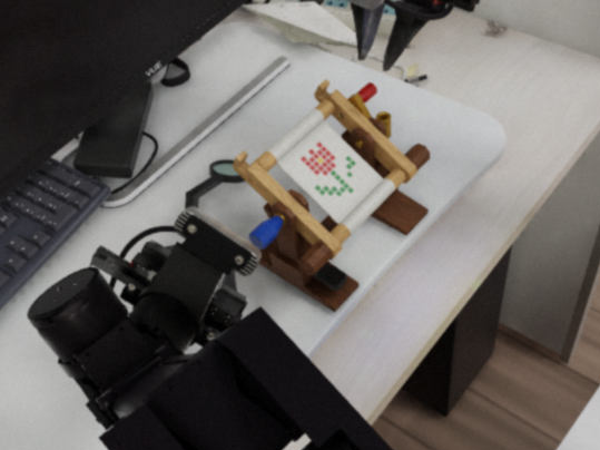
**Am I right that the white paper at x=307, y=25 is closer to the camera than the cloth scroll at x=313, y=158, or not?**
no

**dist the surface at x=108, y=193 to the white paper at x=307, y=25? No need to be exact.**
approximately 37 cm

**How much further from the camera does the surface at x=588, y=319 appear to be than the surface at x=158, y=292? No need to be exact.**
approximately 101 cm

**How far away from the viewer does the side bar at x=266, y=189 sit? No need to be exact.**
approximately 72 cm

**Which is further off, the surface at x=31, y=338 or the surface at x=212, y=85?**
the surface at x=212, y=85

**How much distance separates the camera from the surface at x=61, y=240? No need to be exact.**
approximately 84 cm

